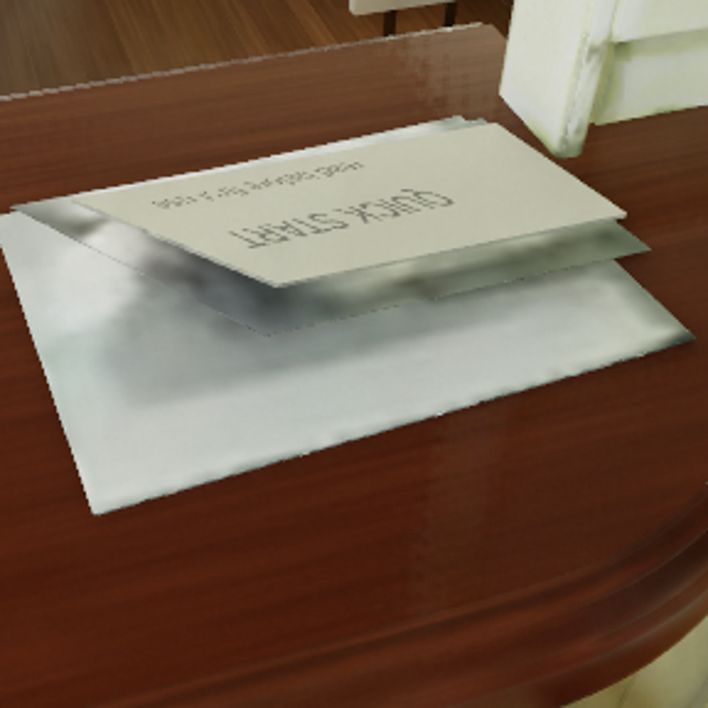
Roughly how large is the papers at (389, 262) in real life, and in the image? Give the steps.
Physical span ≈ 18.6 cm
Edges: (42, 364), (607, 199)
Span in pixels = √((607 − 42)² + (364 − 199)²) = 589 px
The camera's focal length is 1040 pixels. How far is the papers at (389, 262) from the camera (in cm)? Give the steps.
Distance from the camera = focal length × physical span / span in pixels = 1040 × 18.6 / 589 = 32.8 cm
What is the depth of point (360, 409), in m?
0.281
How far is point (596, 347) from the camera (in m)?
0.297
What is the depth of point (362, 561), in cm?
24.9
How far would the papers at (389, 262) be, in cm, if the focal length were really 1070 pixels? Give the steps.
Distance from the camera = focal length × physical span / span in pixels = 1070 × 18.6 / 589 = 33.8 cm
